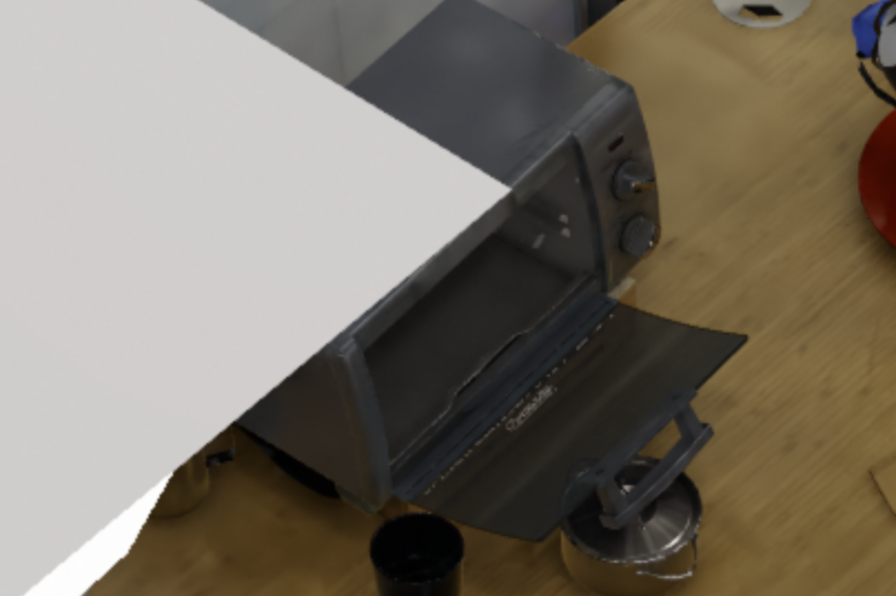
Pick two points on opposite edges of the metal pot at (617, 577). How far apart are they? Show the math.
True size ≈ 10.9 cm
Opposite edges: (566, 563), (696, 565)
Size in the image = √((696 - 566)² + (565 - 563)²) = 130 px
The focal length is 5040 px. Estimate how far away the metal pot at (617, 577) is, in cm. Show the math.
Depth = focal length · true size / size in the image = 5040 · 10.9 / 130 = 422.6 cm
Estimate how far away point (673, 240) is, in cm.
446.5
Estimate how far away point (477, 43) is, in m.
4.288
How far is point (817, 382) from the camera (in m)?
4.345
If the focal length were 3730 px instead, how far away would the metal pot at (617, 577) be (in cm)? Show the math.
Depth = focal length · true size / size in the image = 3730 · 10.9 / 130 = 312.7 cm
